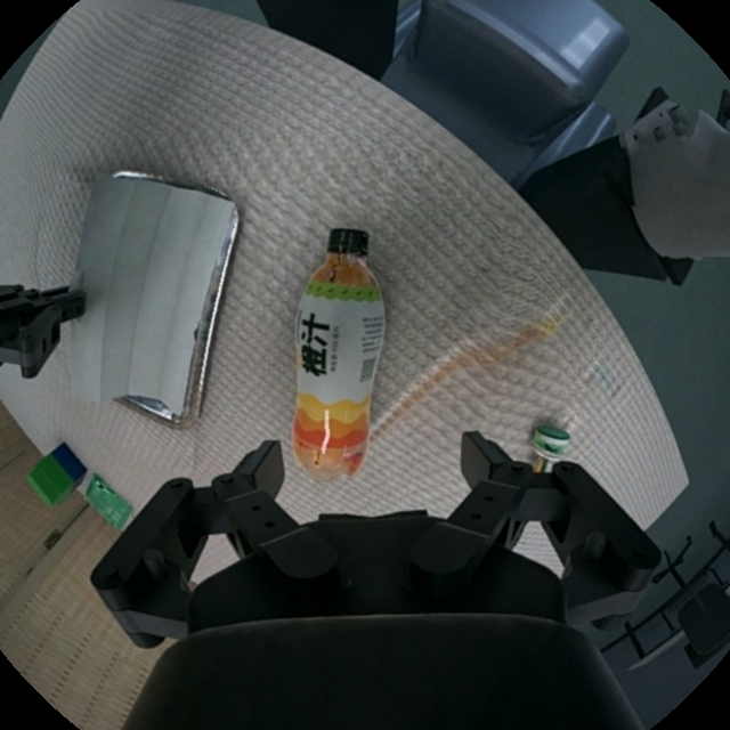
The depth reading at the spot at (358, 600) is 0.05 meters.
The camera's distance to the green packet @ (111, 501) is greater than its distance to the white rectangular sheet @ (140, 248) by 0.16 meters.
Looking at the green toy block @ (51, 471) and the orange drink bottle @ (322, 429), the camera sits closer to the orange drink bottle.
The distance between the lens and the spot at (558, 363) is 0.29 meters.
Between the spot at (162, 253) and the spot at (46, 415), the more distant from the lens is the spot at (46, 415).
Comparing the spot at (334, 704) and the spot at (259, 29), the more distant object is the spot at (259, 29).
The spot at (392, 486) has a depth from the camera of 0.34 meters.
